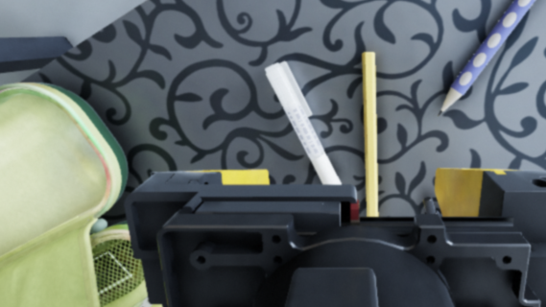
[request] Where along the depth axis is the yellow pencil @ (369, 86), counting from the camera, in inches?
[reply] About 7.8 inches from the camera.
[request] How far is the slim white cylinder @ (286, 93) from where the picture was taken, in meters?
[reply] Looks like 0.213 meters.
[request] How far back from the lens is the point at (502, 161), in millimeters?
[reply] Maybe 197 millimeters.
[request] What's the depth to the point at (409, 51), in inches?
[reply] Its depth is about 7.5 inches.
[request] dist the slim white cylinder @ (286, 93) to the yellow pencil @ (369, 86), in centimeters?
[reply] Best guess: 5.3 centimeters.
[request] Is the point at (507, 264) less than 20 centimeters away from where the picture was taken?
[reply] yes
